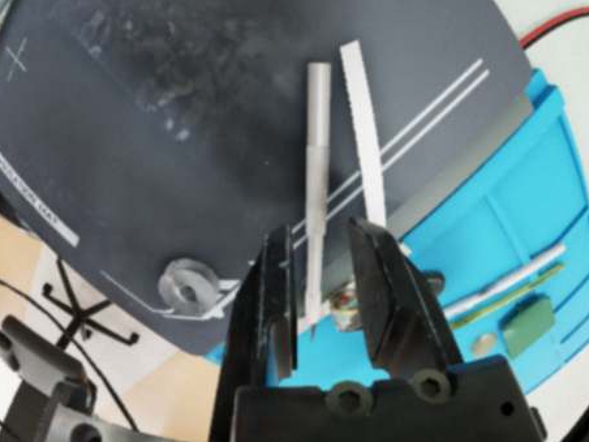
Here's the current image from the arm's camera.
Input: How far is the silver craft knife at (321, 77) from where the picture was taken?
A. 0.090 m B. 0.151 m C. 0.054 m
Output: A
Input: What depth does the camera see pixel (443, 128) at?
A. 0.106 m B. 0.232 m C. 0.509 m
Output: A
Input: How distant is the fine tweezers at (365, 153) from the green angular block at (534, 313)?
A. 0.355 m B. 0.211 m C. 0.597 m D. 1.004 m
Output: B
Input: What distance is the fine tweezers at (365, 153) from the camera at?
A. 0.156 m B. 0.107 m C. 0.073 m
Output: B
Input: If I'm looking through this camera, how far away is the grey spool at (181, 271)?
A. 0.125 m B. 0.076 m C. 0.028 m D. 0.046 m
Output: A
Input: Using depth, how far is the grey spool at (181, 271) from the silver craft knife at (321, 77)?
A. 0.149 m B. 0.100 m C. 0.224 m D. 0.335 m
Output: B
